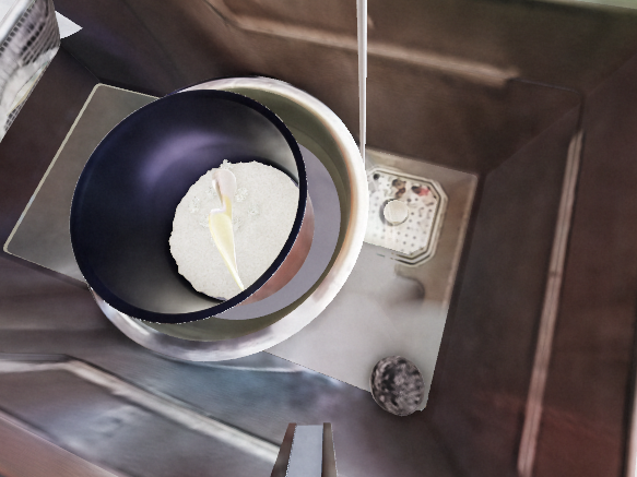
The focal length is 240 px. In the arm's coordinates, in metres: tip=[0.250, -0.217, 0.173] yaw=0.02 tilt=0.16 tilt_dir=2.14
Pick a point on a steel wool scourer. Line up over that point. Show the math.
Steel wool scourer: pixel (393, 379)
Going straight down, the gripper lands at: (334, 351)
Gap right in the picture ≈ 0.071 m
Gap up in the picture ≈ -0.020 m
Picture right, in the arm's axes = (cos(yaw), sin(yaw)) = (cos(0.02), sin(0.02)) = (1.000, 0.020)
Picture up, in the arm's axes = (-sin(yaw), cos(yaw)) = (-0.020, 1.000)
Move = gap right × picture right + gap up × picture up = 0.071 × (1.000, 0.020) + (-0.020) × (-0.020, 1.000) = (0.071, -0.019) m
New position = tip + move = (0.250, -0.217) + (0.071, -0.019) = (0.321, -0.236) m
Distance to move = √(0.071² + (-0.019)²) = 0.073 m
Lined up to begin with (within 0.02 m)? 0.073 ≥ 0.02, so no
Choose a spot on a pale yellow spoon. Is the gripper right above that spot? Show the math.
Pale yellow spoon: pixel (216, 221)
Going straight down, the gripper lands at: (334, 351)
Gap right in the picture ≈ -0.098 m
Gap up in the picture ≈ 0.140 m
Picture right, in the arm's axes = (cos(yaw), sin(yaw)) = (cos(0.02), sin(0.02)) = (1.000, 0.020)
Picture up, in the arm's axes = (-sin(yaw), cos(yaw)) = (-0.020, 1.000)
Move = gap right × picture right + gap up × picture up = -0.098 × (1.000, 0.020) + 0.140 × (-0.020, 1.000) = (-0.101, 0.138) m
New position = tip + move = (0.250, -0.217) + (-0.101, 0.138) = (0.149, -0.079) m
Distance to move = √((-0.101)² + 0.138²) = 0.171 m
Lined up (within 0.02 m)? 0.171 ≥ 0.02, so no
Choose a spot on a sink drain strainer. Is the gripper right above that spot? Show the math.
Sink drain strainer: pixel (397, 200)
Going straight down, the gripper lands at: (334, 351)
Gap right in the picture ≈ 0.092 m
Gap up in the picture ≈ 0.208 m
Picture right, in the arm's axes = (cos(yaw), sin(yaw)) = (cos(0.02), sin(0.02)) = (1.000, 0.020)
Picture up, in the arm's axes = (-sin(yaw), cos(yaw)) = (-0.020, 1.000)
Move = gap right × picture right + gap up × picture up = 0.092 × (1.000, 0.020) + 0.208 × (-0.020, 1.000) = (0.088, 0.210) m
New position = tip + move = (0.250, -0.217) + (0.088, 0.210) = (0.338, -0.007) m
Distance to move = √(0.088² + 0.210²) = 0.228 m
Lined up (within 0.02 m)? 0.228 ≥ 0.02, so no
